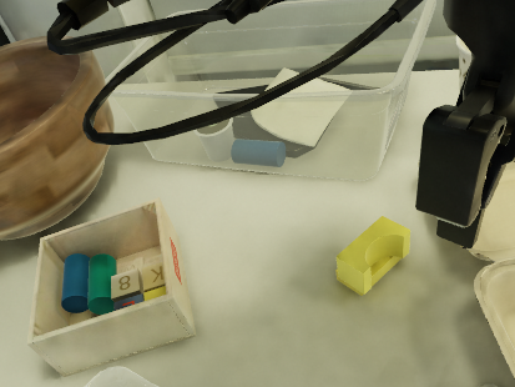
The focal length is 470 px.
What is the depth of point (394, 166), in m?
0.51
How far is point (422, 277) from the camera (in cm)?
41.0
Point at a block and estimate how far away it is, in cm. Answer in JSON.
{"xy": [134, 284], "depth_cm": 44.9}
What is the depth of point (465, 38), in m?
0.20
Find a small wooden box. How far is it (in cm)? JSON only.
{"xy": [99, 341], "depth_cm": 41.1}
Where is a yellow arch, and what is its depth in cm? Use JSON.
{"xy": [383, 234], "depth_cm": 39.5}
